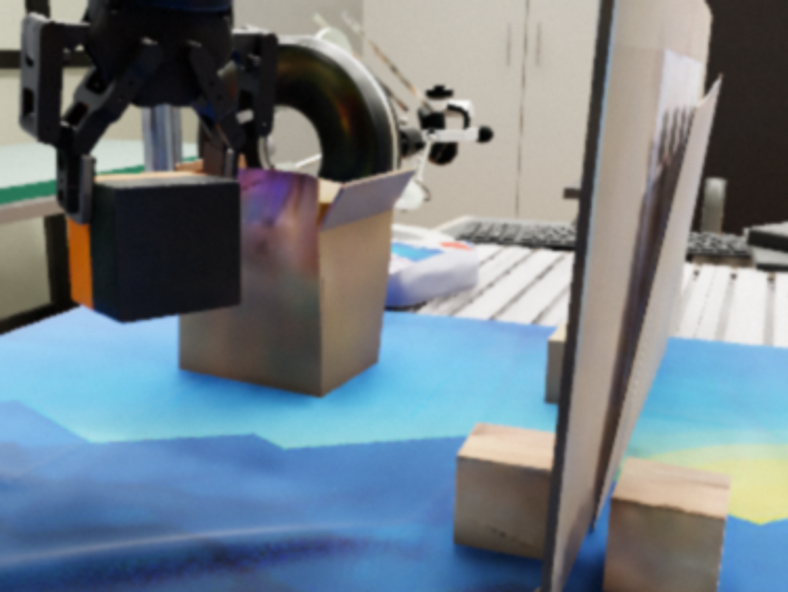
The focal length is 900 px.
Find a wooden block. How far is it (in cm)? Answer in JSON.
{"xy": [692, 503], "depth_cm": 40.5}
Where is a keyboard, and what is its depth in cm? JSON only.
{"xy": [521, 233], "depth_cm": 127.1}
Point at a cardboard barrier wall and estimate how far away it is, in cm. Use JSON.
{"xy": [657, 53], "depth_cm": 44.7}
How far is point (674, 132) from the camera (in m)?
0.577
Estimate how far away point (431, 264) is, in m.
0.911
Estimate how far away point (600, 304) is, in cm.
40.1
